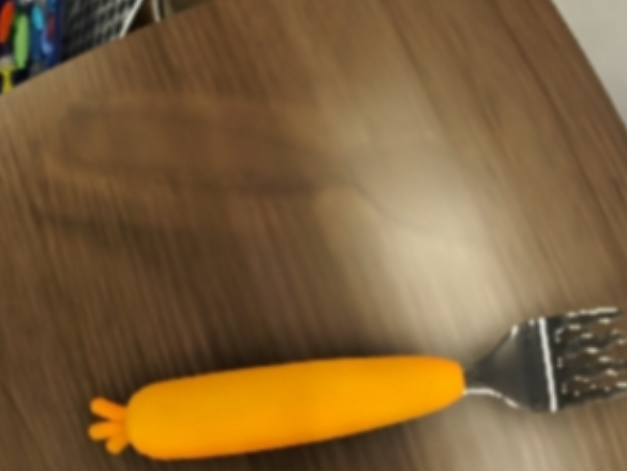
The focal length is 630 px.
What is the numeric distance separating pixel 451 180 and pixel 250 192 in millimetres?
60

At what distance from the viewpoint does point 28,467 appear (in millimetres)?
166

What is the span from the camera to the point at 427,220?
183 millimetres

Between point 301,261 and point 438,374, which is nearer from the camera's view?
point 438,374

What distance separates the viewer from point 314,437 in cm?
15.3

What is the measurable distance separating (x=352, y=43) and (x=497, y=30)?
0.05 metres

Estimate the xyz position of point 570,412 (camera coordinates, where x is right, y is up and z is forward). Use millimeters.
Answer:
(76, -49, 169)

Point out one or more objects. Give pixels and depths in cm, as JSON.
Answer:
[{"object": "orange handled fork", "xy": [282, 395], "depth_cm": 15.2}]

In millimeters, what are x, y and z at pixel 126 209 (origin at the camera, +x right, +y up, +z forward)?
(-56, 8, 185)

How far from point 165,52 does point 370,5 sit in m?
0.07

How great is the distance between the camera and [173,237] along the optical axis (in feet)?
0.60

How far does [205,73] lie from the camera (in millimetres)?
196

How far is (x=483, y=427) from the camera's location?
16.8 cm

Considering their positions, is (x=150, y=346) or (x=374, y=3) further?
(x=374, y=3)

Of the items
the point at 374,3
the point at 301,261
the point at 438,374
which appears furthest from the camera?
the point at 374,3

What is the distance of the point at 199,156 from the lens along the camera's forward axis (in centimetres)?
18.9

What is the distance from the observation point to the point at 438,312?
0.578ft

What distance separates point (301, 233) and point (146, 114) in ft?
0.21
